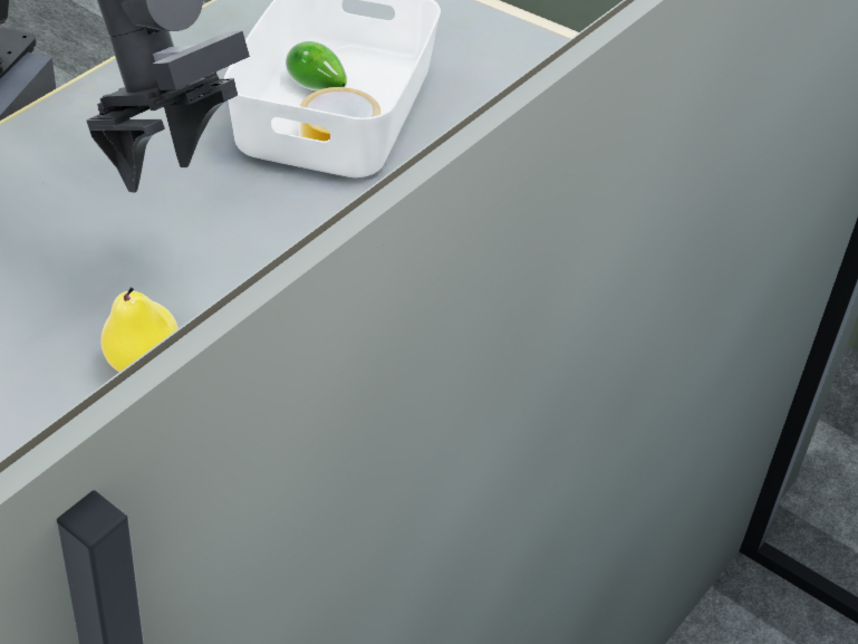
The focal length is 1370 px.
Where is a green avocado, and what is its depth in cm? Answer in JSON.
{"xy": [301, 61], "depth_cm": 166.4}
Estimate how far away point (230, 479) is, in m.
0.759
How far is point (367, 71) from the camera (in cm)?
172.5
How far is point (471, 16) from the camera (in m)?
1.825
